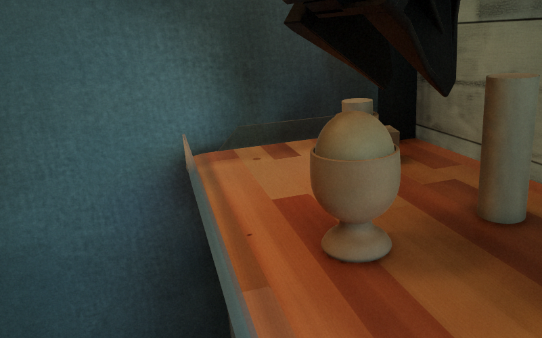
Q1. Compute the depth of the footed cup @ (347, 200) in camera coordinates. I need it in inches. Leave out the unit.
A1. 8.8

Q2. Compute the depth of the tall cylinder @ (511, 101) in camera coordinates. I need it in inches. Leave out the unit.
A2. 9.6

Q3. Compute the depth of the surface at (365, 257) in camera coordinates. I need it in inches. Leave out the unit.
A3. 9.3

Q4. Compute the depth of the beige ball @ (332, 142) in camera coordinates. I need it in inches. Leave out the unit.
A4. 8.8

